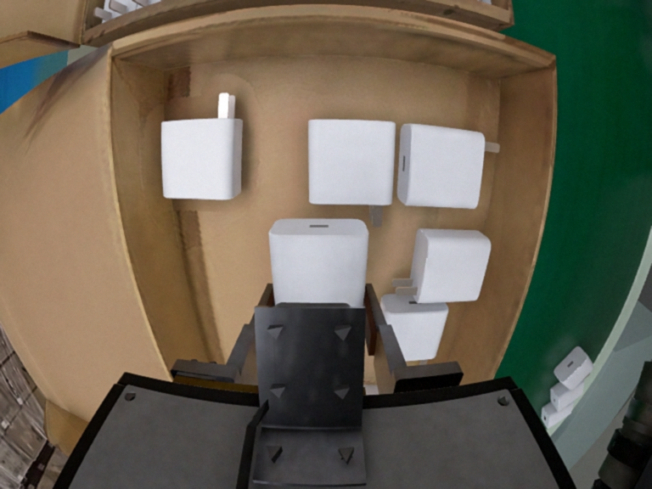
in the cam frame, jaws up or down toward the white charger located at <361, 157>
up

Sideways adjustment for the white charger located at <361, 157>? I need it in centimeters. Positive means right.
2.4

